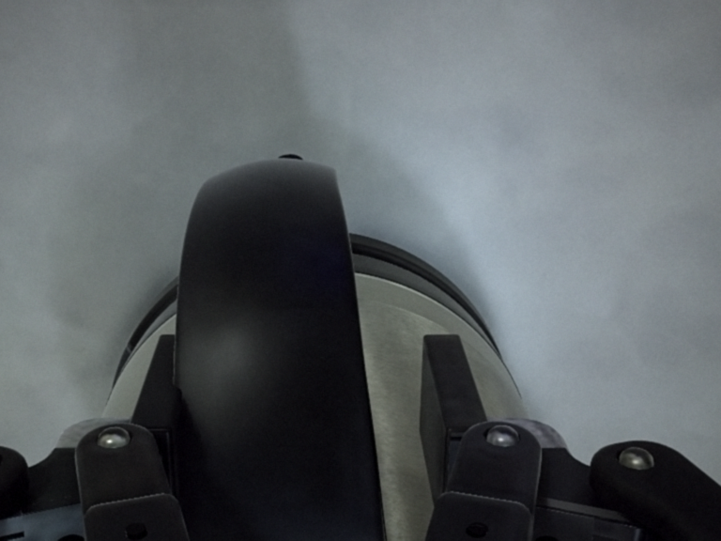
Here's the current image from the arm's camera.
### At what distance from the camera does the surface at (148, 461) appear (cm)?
Somewhere near 13.6 centimeters.

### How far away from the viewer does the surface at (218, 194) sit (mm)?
The camera is 195 millimeters from the surface at (218, 194).

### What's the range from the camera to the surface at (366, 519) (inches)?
I'd say 6.4 inches.

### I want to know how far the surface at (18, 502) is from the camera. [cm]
Looks like 13.7 centimeters.

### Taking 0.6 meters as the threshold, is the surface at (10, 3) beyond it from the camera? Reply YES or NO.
NO

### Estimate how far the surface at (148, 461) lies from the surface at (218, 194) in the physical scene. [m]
Around 0.072 meters, point to point.

